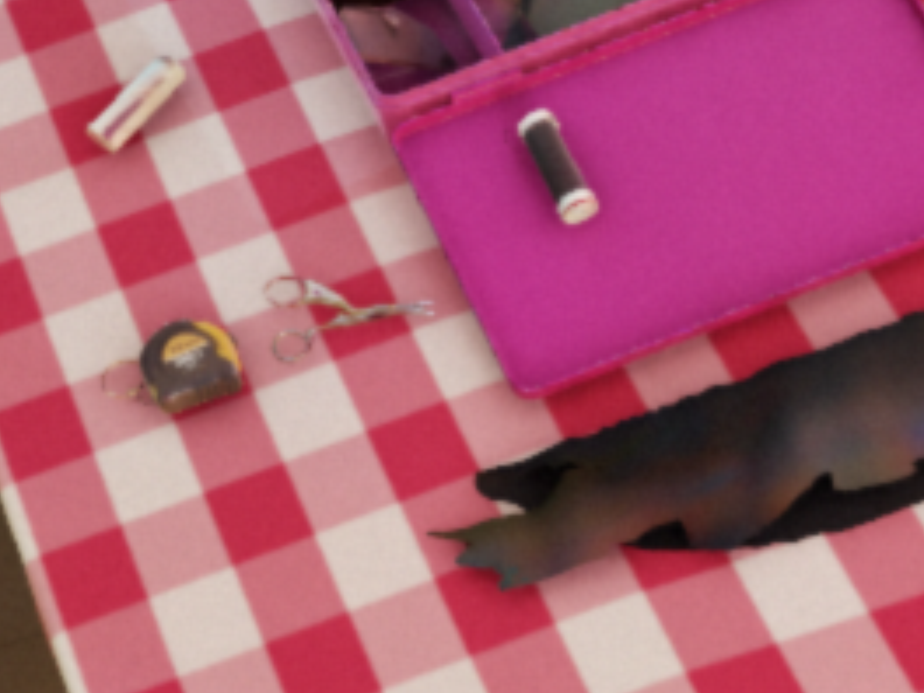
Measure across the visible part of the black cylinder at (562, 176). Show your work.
True size ≈ 6.2 cm
Edges: (532, 115), (584, 220)
Apparent size = √((584 − 532)² + (220 − 115)²) = 117 px
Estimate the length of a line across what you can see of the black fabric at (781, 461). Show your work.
True size ≈ 8.7 cm
Edges: (750, 374), (810, 538)
Apparent size = √((810 − 750)² + (538 − 374)²) = 175 px
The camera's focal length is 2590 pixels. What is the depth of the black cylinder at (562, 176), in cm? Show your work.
Depth = focal length × true size / apparent size = 2590 × 6.2 / 117 = 137.2 cm
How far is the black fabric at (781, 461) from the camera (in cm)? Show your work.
Depth = focal length × true size / apparent size = 2590 × 8.7 / 175 = 128.8 cm
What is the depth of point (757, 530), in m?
1.226
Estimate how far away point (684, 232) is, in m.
1.329
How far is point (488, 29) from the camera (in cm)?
138.5
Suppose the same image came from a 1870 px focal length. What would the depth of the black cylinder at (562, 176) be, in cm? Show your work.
Depth = focal length × true size / apparent size = 1870 × 6.2 / 117 = 99.1 cm
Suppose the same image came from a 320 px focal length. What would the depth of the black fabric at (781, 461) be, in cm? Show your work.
Depth = focal length × true size / apparent size = 320 × 8.7 / 175 = 15.9 cm
